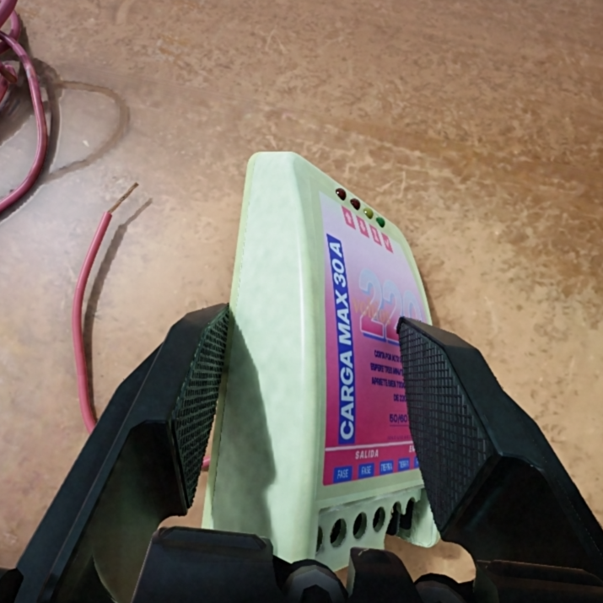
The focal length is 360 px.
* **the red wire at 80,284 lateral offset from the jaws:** Left by 9.3 cm
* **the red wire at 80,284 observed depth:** 15.0 cm
